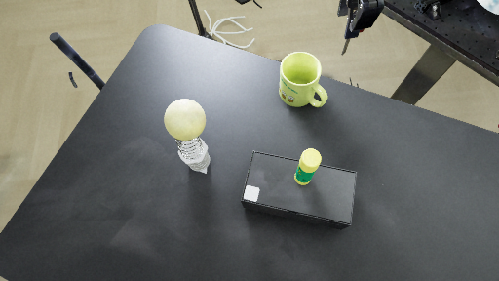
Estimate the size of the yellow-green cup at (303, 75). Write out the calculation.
Actual span ≈ 12.0 cm
Edges: (303, 51), (303, 106)
Span in pixels = 106 − 51 = 55 px
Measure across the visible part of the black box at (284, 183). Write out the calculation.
Actual span ≈ 19.6 cm
Edges: (247, 176), (352, 198)
Span in pixels = √((352 − 247)² + (198 − 176)²) = 107 px
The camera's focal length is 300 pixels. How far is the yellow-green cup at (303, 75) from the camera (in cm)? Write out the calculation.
Depth = focal length × actual span / span in pixels = 300 × 12.0 / 55 = 65.5 cm
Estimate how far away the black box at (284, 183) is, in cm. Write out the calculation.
Depth = focal length × actual span / span in pixels = 300 × 19.6 / 107 = 55.0 cm
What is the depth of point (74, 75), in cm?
167.1
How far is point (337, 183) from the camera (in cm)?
55.3
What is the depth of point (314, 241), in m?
0.588
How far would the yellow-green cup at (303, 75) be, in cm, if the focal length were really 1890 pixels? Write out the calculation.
Depth = focal length × actual span / span in pixels = 1890 × 12.0 / 55 = 412.4 cm
